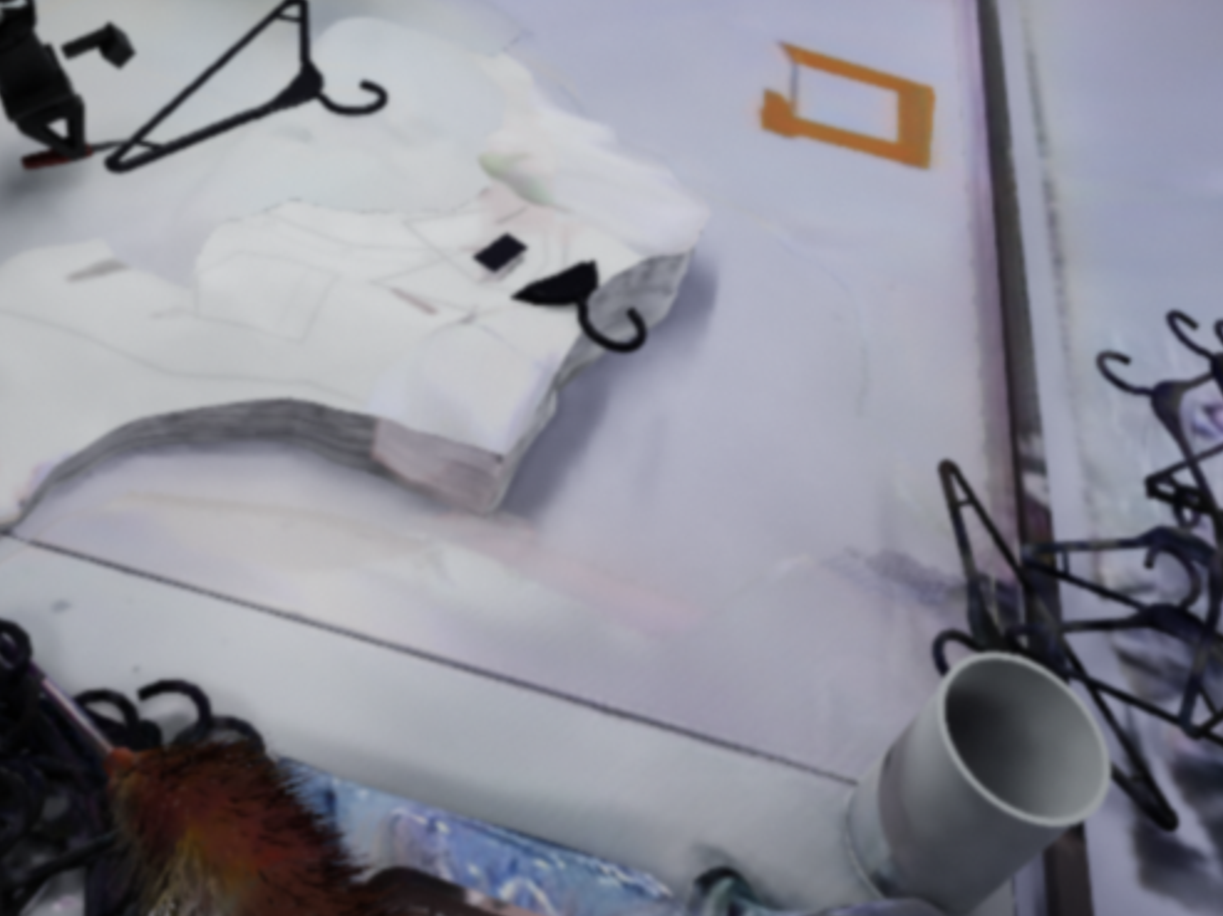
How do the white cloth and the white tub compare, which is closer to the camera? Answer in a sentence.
It's the white tub.
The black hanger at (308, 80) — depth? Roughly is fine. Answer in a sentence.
The black hanger at (308, 80) sits about 1.5 m away.
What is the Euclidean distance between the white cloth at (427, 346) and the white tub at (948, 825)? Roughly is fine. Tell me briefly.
roughly 0.6 m
